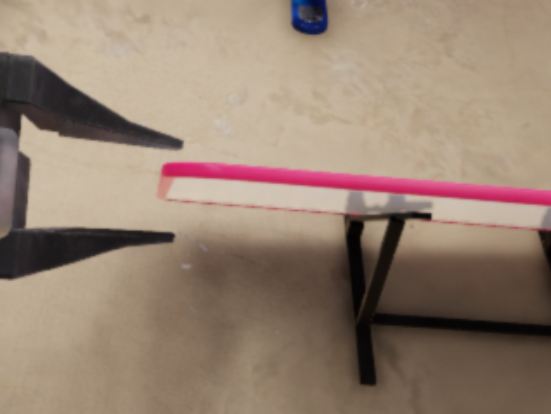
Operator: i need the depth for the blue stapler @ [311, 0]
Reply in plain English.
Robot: From the viewpoint of this photo, the blue stapler @ [311, 0] is 0.856 m away.
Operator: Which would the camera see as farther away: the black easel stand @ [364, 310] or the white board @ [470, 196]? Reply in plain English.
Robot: Of the black easel stand @ [364, 310] and the white board @ [470, 196], the more distant from the viewpoint is the black easel stand.
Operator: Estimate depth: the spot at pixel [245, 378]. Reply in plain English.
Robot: The spot at pixel [245, 378] lies at roughly 0.555 m from the camera.
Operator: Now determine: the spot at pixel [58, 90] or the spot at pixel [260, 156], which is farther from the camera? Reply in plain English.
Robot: Between the spot at pixel [58, 90] and the spot at pixel [260, 156], the more distant from the lens is the spot at pixel [260, 156].
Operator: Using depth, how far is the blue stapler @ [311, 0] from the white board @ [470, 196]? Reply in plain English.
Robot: The straight-line distance between the blue stapler @ [311, 0] and the white board @ [470, 196] is 0.559 m.
